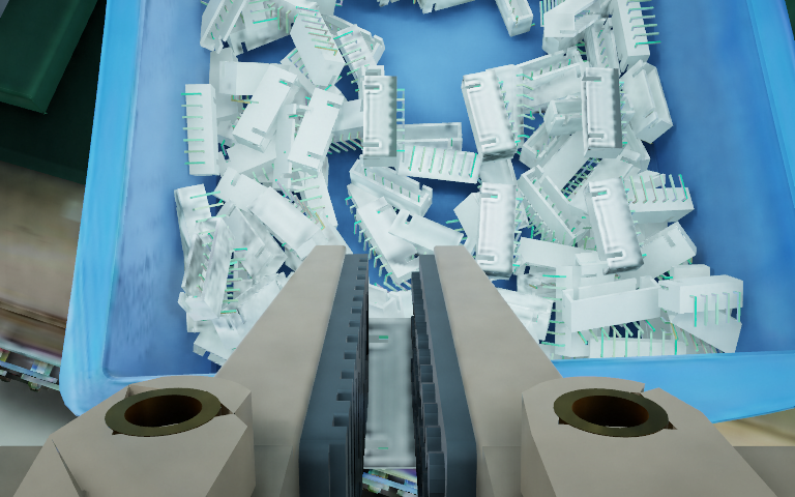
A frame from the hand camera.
To center on the white connector at (611, 238), the arm must translate right.
The white connector at (611, 238) sits 166 mm from the camera.
